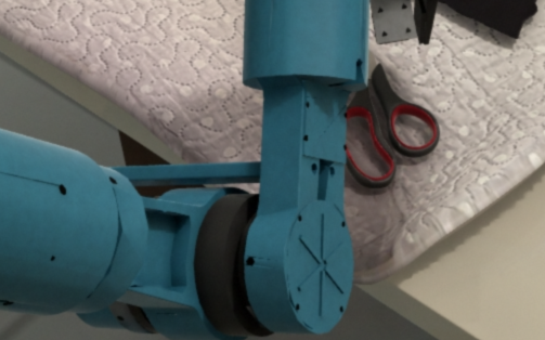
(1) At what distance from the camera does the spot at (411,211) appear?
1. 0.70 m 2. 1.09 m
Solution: 2
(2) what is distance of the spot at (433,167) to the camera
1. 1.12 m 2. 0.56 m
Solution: 1
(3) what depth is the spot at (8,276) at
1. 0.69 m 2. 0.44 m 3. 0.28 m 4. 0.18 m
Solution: 1
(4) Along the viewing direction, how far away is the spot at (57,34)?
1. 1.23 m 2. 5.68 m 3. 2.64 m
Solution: 1
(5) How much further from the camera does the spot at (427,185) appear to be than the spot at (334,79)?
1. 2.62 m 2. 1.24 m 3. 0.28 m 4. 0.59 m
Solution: 3
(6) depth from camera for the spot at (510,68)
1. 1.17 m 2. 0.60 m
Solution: 1
